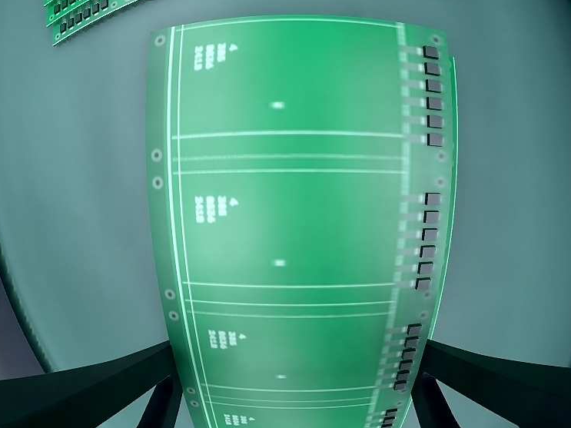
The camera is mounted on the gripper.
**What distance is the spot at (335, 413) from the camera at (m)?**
Around 0.082 meters.

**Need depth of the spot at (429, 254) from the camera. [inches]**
Around 2.7 inches.

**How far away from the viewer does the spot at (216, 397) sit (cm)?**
Around 8.3 centimeters.

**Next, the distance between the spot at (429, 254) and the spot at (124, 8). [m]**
Around 0.142 meters.

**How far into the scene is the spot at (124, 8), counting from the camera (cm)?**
Around 8.3 centimeters.

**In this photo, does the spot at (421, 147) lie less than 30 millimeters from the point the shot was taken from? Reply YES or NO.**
NO.

